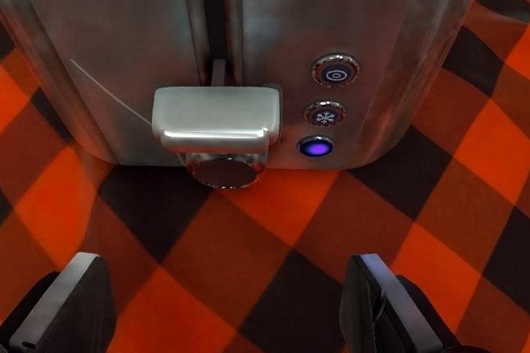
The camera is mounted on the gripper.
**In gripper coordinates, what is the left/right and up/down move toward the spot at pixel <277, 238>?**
right 1.9 cm / down 1.7 cm

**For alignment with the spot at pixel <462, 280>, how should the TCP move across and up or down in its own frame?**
right 10.0 cm / down 3.3 cm

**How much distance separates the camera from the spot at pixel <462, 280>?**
14.3 cm

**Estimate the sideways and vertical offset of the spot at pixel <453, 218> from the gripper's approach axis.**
right 9.9 cm / down 1.1 cm

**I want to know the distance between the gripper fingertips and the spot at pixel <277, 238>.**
6.6 cm

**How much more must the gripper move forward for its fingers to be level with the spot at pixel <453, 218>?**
6.1 cm

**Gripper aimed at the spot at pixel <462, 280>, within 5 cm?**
no

